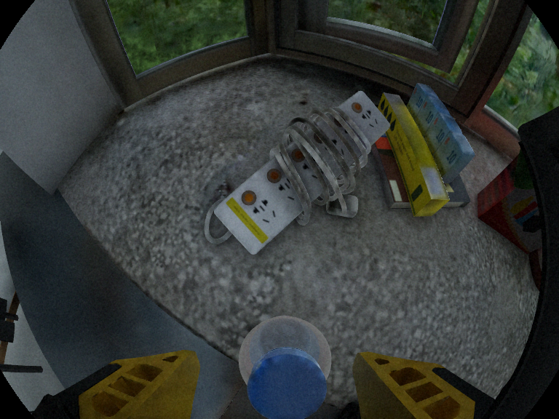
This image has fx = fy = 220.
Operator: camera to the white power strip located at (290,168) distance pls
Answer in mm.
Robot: Around 277 millimeters
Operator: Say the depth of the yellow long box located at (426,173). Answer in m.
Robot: Around 0.281 meters
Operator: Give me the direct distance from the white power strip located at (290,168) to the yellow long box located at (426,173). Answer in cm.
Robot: Around 20.8 centimeters
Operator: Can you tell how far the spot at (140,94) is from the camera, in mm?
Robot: Around 505 millimeters
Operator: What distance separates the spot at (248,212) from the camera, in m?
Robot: Around 0.284 meters
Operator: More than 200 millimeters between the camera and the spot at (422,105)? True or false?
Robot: True
